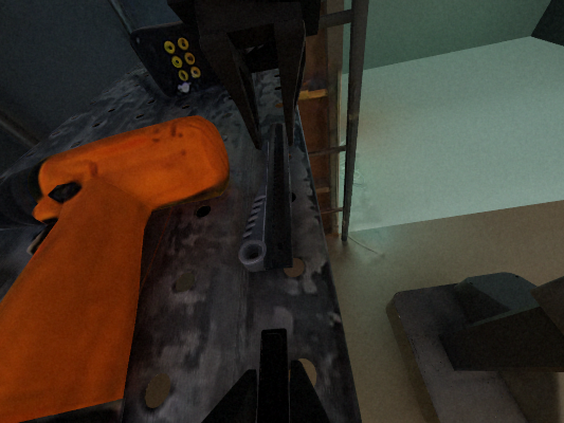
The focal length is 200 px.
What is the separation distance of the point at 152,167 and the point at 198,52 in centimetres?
23.6

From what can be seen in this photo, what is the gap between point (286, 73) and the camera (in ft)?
0.478

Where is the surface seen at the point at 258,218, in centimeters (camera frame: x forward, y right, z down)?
(13.5, -1.4, 0.4)

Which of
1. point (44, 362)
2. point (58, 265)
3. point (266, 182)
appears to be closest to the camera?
point (44, 362)

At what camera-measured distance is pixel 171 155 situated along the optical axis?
12.7 cm

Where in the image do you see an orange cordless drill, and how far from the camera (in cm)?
(68, 306), 8.7 cm

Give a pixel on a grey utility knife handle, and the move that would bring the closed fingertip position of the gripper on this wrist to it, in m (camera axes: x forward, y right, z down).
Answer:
[262,233], offset (0.059, -0.009, -0.044)

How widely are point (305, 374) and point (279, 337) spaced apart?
0.019 metres

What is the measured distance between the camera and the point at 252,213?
138 millimetres

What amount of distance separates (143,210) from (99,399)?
0.098 meters

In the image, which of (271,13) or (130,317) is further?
(271,13)

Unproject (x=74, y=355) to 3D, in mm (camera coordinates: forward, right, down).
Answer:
(79, -75, 52)

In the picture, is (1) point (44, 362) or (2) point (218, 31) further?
(2) point (218, 31)

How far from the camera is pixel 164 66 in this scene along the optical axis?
286 millimetres

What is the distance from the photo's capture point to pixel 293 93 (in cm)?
15.3

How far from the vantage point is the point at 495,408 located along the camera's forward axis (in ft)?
2.157

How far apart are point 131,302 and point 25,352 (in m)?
0.034

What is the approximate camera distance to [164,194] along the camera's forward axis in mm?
139

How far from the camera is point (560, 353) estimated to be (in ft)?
1.221
